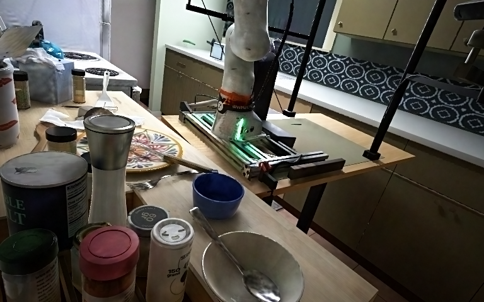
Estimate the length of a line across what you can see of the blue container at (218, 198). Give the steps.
Physical size ~ 10.2 cm
Edges: (192, 184), (238, 207)
Size in the image = sqrt((238 - 192)**2 + (207 - 184)**2) = 51 px
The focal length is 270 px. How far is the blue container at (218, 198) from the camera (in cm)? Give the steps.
Distance from the camera = focal length * physical size / size in the image = 270 * 10.2 / 51 = 54.0 cm
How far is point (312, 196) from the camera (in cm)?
169.9
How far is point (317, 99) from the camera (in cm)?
191.2
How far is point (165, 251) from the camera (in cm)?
29.4
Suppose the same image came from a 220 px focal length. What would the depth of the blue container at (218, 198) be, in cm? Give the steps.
Distance from the camera = focal length * physical size / size in the image = 220 * 10.2 / 51 = 44.0 cm
